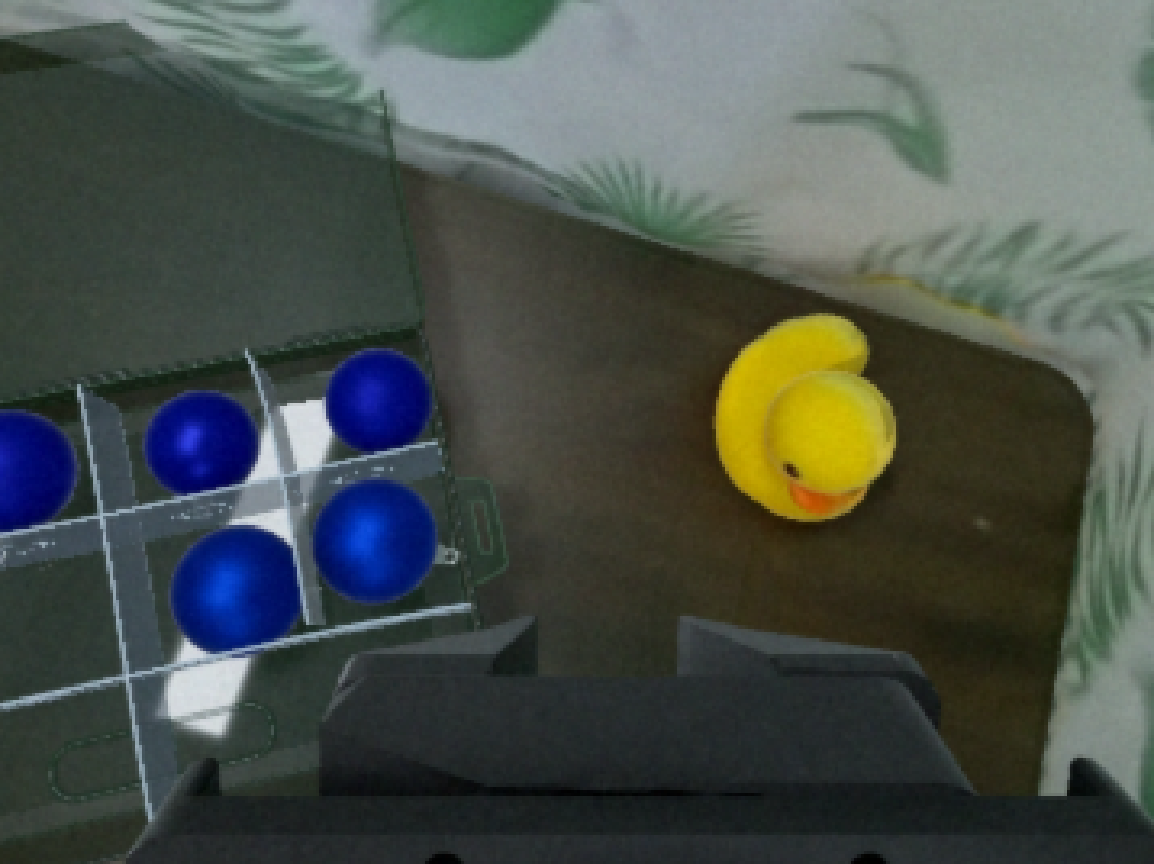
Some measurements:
Prompt: Estimate how far from the lens the yellow rubber duck is. [inches] Format: JSON
Response: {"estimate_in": 18.2}

Prompt: Jaw opening for the yellow rubber duck, in inches? Format: JSON
Response: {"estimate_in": 3.2}

